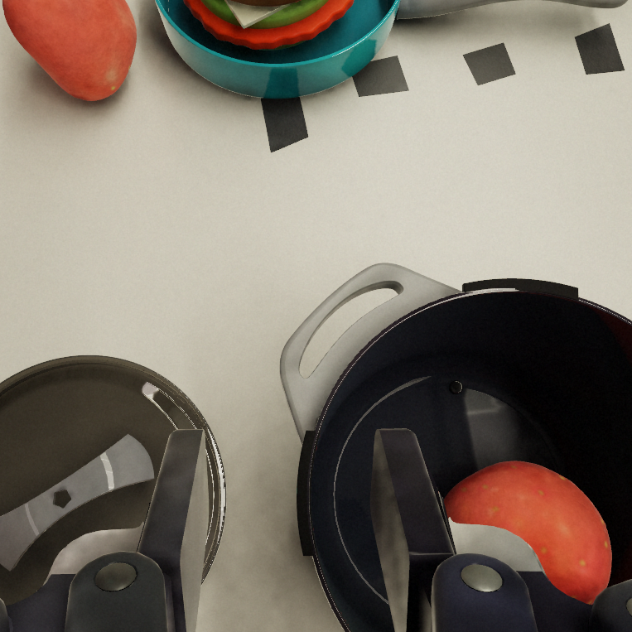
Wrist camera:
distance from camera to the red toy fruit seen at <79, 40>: 269 millimeters
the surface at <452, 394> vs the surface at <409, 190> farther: the surface at <409, 190>
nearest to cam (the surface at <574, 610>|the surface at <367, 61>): the surface at <574, 610>
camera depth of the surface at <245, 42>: 297 millimeters
